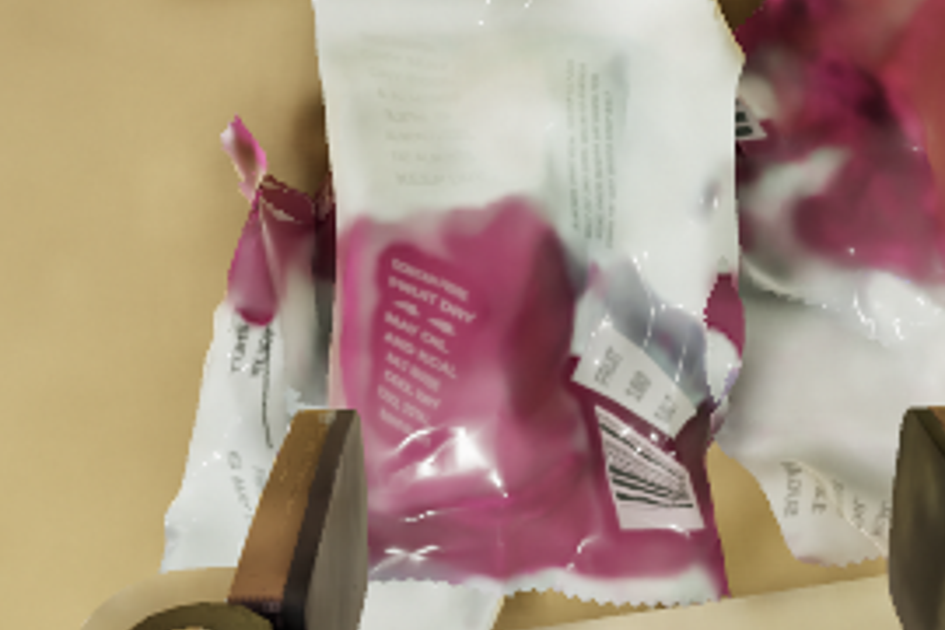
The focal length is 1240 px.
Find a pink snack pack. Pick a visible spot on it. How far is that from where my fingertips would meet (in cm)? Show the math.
Where the fingertips would meet: at (629, 488), depth ≈ 13.6 cm
Pink snack pack: at (607, 173), depth ≈ 20.0 cm
Forward = object depth - fingertip depth = 20.0 - 13.6 = 6.4 cm
Right of the fingertips ≈ 0.1 cm
Down from the fingertips ≈ -3.8 cm
Total distance = sqrt(forward^2 + right^2 + down^2) = sqrt(6.4^2 + 0.1^2 + (-3.8)^2) = 7.4 cm
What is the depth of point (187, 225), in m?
0.233
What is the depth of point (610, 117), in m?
0.200
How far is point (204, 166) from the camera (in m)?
0.229
